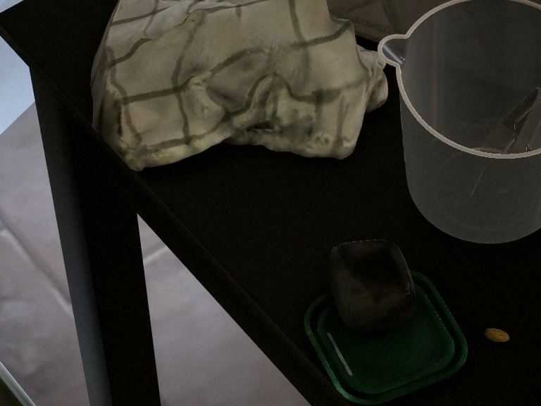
Question: I'd like the distance from the camera to pixel column 113, row 308. Answer in m. Leave out the unit.
Answer: 1.69

Question: How far is the nut at column 491, row 333 from me, looking through this camera? Answer in m. Leave out the unit.
Answer: 1.26

Question: Compute the depth of pixel column 323, row 113 in camera coordinates. Answer in m. Leave out the unit.
Answer: 1.34

Question: closest to cam between pixel column 156, row 379 and pixel column 465, row 395?
Answer: pixel column 465, row 395

Question: From this vantage point, how far off is pixel column 153, row 220? Answer in m. Leave out the unit.
Answer: 1.42

Question: What's the z-distance of pixel column 372, row 304 from the camera? Answer in m. Leave out the unit.
Answer: 1.23

Question: What depth does the camera see pixel column 203, row 54 at? Answer in m. Leave out the unit.
Answer: 1.34

